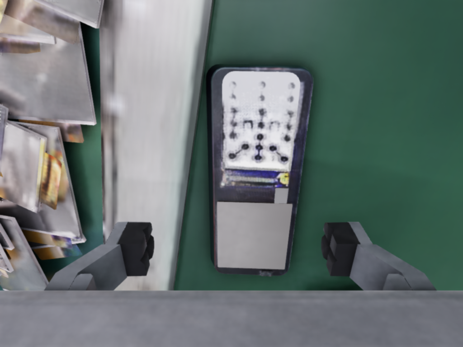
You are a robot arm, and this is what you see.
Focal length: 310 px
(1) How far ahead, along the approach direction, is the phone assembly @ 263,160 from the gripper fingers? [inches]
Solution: 1.2 inches.
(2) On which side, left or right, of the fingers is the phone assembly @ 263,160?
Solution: My answer: right.
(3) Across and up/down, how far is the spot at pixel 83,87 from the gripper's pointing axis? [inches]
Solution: To line the gripper up with the spot at pixel 83,87 in its own frame, it should move 2.8 inches left and 2.4 inches up.
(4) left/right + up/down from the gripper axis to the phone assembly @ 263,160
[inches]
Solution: Aligning the claw with the phone assembly @ 263,160 in the gripper's frame takes 0.5 inches right and 0.9 inches up.
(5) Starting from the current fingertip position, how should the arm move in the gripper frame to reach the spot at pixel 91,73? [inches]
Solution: Estimate: 2.8 inches left, 2.5 inches up and 1.6 inches forward.
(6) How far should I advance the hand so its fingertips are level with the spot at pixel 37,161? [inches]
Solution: About 1.0 inches along the axis.
